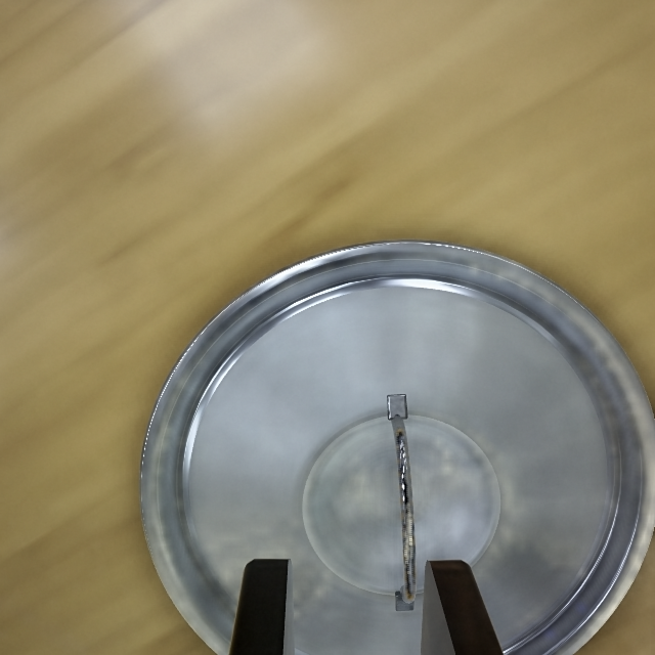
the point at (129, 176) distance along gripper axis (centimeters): 5
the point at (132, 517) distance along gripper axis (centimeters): 5
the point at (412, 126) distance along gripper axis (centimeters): 5
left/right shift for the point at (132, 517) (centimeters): 5 to the left
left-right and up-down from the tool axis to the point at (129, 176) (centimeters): 5 to the left, 7 up
